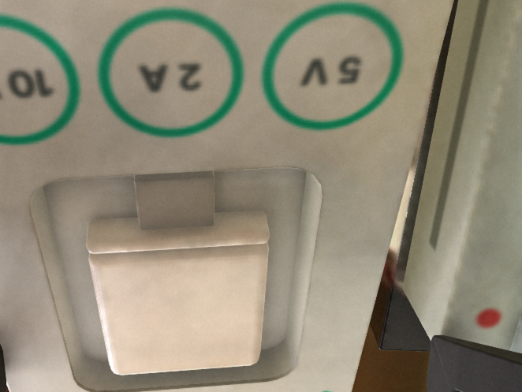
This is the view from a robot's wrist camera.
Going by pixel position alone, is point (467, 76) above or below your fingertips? above
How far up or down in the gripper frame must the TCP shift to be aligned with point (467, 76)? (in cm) up 6.5cm
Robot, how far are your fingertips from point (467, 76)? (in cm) 8.6cm
